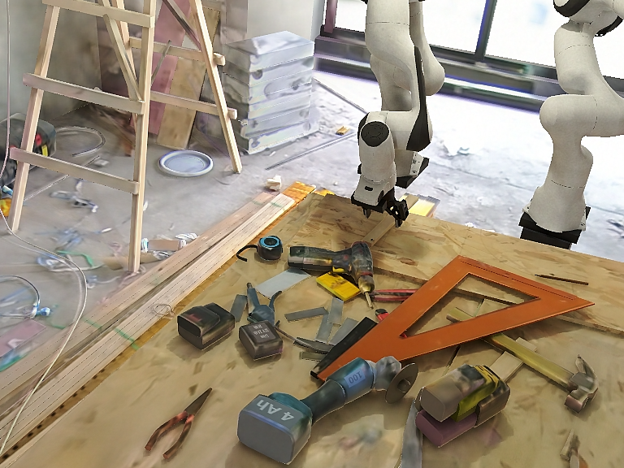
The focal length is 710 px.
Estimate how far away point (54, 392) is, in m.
2.40
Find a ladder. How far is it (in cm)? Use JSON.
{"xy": [119, 40], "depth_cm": 287.8}
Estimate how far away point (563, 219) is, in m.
2.05
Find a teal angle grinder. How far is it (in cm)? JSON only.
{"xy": [282, 418], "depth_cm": 128.2}
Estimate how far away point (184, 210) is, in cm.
356.6
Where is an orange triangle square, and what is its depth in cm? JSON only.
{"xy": [530, 311], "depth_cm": 168.0}
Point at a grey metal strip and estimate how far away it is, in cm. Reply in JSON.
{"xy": [296, 316], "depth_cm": 165.7}
